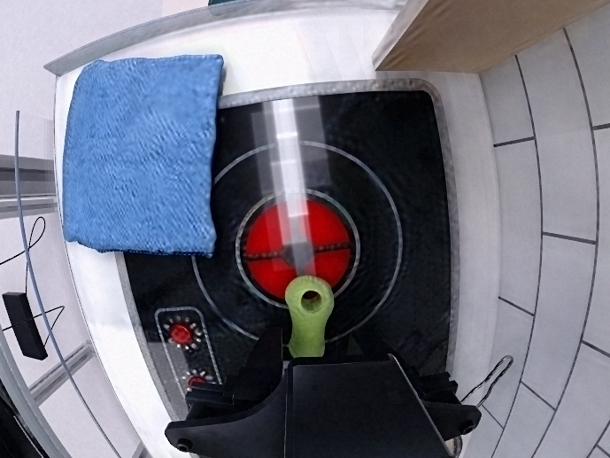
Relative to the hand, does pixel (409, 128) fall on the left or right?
right
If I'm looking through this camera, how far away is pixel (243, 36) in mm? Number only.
135
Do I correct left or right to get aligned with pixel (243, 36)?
left
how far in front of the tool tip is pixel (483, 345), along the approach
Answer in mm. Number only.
21
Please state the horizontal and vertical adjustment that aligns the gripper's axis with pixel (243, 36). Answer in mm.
39 to the left, then 159 up
